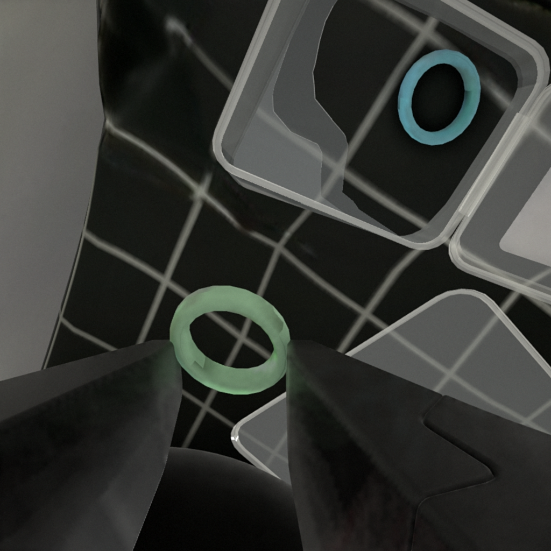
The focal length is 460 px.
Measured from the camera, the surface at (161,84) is 0.119 m away.
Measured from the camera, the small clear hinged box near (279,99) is 0.115 m away.
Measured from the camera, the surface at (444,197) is 0.121 m away.
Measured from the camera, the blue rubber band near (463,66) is 0.102 m away.
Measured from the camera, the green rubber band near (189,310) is 0.068 m away.
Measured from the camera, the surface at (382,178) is 0.121 m away.
